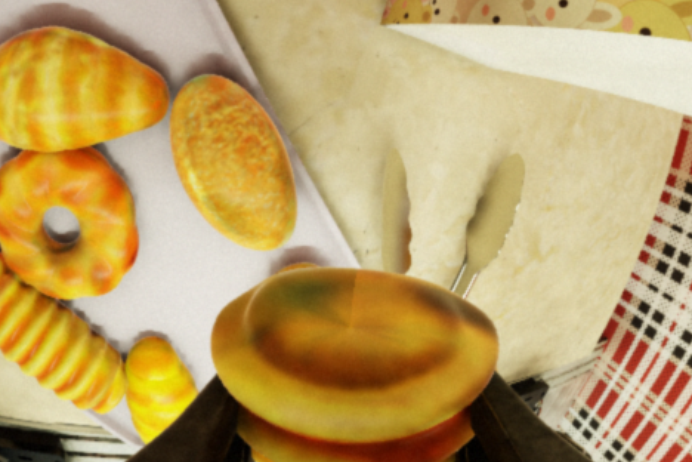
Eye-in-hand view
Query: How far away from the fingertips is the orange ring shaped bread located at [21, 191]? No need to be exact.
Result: 9 inches.
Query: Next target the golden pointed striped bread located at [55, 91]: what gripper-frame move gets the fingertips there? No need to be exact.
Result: Left by 6 inches, then up by 2 inches, then forward by 4 inches.
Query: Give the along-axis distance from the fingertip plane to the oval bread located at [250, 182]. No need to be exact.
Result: 5 inches.
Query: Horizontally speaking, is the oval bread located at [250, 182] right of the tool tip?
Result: Nope.
